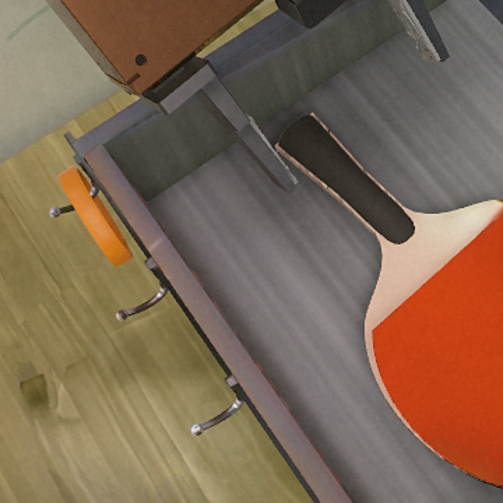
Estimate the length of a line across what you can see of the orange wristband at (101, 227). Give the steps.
Real span ≈ 6.5 cm
Endpoints: (66, 170), (124, 263)
Span in pixels = √((124 - 66)² + (263 - 170)²) = 110 px
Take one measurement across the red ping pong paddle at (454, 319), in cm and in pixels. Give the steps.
Real span ≈ 14.2 cm
Endpoints: (411, 433), (500, 199)
Span in pixels = √((500 - 411)² + (433 - 199)²) = 250 px
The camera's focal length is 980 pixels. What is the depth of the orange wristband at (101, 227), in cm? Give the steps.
Distance from the camera = focal length × real span / span in pixels = 980 × 6.5 / 110 = 57.9 cm
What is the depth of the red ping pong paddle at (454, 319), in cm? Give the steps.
Distance from the camera = focal length × real span / span in pixels = 980 × 14.2 / 250 = 55.7 cm
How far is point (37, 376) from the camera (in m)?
0.91
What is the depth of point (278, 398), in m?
0.46
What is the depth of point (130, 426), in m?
0.88
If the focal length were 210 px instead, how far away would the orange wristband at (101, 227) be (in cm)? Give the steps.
Distance from the camera = focal length × real span / span in pixels = 210 × 6.5 / 110 = 12.4 cm
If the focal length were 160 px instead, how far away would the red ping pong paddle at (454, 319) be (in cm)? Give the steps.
Distance from the camera = focal length × real span / span in pixels = 160 × 14.2 / 250 = 9.1 cm
